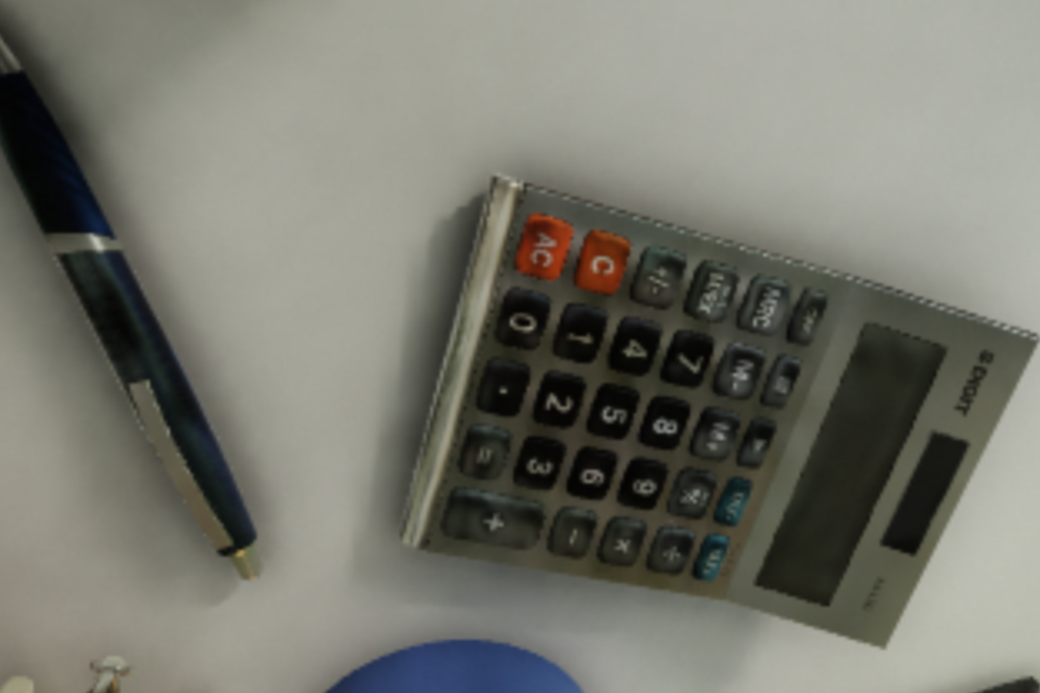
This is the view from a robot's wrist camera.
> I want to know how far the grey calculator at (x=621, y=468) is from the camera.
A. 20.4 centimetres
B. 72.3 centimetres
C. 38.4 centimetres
A. 20.4 centimetres
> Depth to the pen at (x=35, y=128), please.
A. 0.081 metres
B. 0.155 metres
B. 0.155 metres
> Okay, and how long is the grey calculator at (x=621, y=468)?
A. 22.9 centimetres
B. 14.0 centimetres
B. 14.0 centimetres
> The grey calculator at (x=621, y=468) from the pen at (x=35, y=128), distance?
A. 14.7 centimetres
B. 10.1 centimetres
A. 14.7 centimetres
